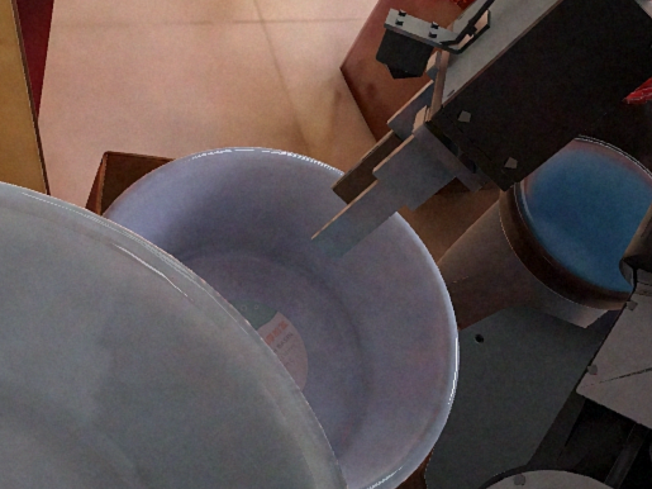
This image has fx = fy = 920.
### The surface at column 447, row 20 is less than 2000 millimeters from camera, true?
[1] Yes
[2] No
1

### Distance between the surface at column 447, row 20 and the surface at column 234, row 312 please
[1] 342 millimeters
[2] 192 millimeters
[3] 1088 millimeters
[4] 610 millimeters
3

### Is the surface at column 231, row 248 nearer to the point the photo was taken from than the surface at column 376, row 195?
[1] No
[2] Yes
1

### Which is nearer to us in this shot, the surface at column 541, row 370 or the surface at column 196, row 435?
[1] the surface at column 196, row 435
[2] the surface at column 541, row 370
1

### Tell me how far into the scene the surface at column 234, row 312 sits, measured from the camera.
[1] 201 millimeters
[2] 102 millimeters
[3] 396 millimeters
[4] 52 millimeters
3

